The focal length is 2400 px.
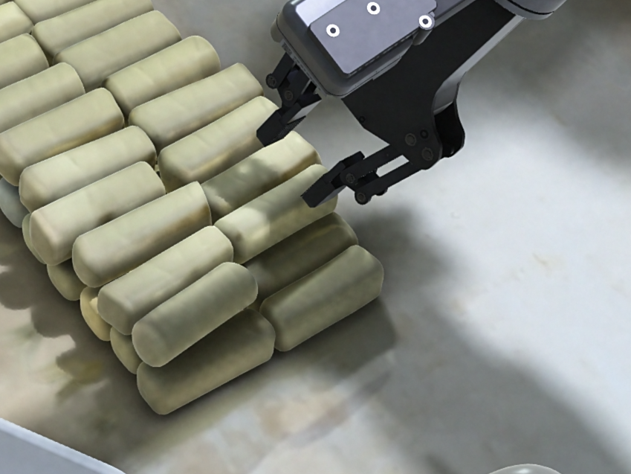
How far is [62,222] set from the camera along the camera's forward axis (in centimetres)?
111.3

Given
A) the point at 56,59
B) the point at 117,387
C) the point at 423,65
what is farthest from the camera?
the point at 56,59

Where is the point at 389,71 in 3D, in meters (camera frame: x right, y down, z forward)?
(0.033, -0.073, 1.053)

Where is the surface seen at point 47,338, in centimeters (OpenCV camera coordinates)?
(-12.6, 4.8, 112.8)

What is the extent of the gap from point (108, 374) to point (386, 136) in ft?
0.57

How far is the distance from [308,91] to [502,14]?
0.12 meters

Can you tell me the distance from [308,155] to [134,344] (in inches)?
5.49

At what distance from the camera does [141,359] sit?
110.2cm

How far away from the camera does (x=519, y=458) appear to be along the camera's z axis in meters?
1.09

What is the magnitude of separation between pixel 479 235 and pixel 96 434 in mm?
221

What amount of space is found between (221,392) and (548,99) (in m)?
0.26

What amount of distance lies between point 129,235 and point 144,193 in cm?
2.9

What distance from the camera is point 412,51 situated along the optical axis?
104.5 centimetres

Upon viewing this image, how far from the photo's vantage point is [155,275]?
1.09 meters

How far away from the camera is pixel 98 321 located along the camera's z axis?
1.11 m

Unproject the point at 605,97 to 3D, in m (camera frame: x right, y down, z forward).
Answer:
(0.151, -0.073, 1.248)

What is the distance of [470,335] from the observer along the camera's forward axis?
3.737ft

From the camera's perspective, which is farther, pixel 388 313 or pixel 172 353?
pixel 388 313

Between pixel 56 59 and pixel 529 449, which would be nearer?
pixel 529 449

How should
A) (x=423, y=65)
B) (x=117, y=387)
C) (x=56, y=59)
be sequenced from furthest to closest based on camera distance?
1. (x=56, y=59)
2. (x=117, y=387)
3. (x=423, y=65)

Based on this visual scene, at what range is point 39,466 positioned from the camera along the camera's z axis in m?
1.05

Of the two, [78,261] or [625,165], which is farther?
[625,165]

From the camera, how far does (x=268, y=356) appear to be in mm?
1116
